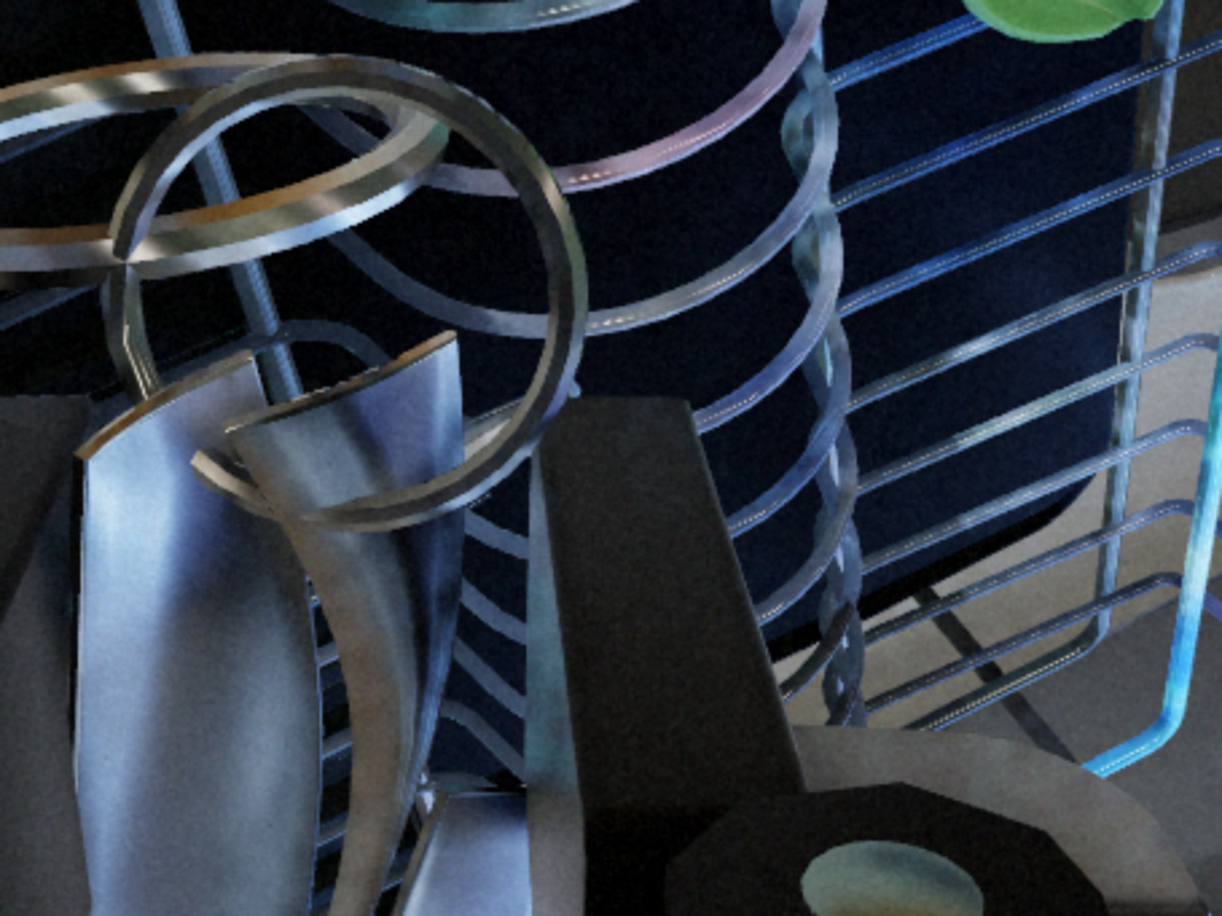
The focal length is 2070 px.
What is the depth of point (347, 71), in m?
0.079
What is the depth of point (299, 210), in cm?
8.4
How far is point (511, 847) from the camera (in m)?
0.099
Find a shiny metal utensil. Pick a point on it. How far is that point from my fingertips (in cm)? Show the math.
Where the fingertips would meet: at (316, 592), depth ≈ 9.9 cm
Shiny metal utensil: at (154, 589), depth ≈ 8.6 cm
Ahead = object depth − fingertip depth = 8.6 − 9.9 = -1.3 cm
Right of the fingertips ≈ -0.6 cm
Down from the fingertips ≈ -0.1 cm
Straight-line distance = √(ahead² + right² + down²) = √((-1.3)² + (-0.6)² + (-0.1)²) = 1.4 cm
